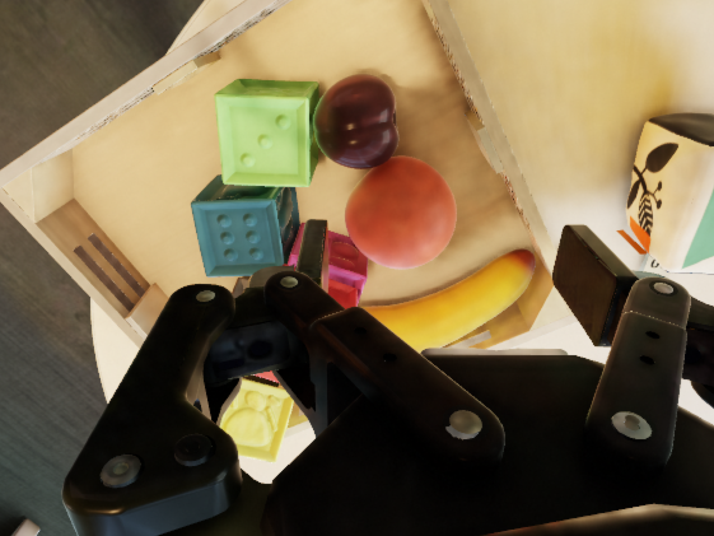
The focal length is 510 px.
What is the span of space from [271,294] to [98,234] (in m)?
0.322

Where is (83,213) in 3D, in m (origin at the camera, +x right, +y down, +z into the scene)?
(-0.205, -0.041, 0.379)

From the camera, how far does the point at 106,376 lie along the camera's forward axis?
46.7 cm

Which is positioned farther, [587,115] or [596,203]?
[596,203]

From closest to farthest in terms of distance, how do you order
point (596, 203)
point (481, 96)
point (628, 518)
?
point (628, 518), point (481, 96), point (596, 203)

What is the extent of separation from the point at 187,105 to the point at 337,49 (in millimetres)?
108

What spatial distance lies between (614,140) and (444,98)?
122 mm

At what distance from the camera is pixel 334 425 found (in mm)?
86

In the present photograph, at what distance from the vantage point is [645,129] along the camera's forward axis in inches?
13.11

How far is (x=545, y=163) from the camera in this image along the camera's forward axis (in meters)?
0.359

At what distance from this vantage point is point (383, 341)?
0.093 metres

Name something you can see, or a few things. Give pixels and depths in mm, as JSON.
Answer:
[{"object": "dark red fruit", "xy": [354, 116], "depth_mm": 296}, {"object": "round reddish fruit", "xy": [410, 229], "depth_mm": 304}, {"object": "green block", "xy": [288, 152], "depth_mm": 305}]

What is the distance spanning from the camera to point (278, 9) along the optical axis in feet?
1.024

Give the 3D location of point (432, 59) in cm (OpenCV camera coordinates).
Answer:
(4.8, -13.3, 32.4)

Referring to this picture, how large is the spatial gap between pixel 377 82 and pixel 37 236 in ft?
0.806

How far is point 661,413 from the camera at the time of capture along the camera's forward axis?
0.261ft

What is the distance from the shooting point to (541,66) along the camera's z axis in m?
0.329

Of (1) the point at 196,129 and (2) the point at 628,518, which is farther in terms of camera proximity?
(1) the point at 196,129
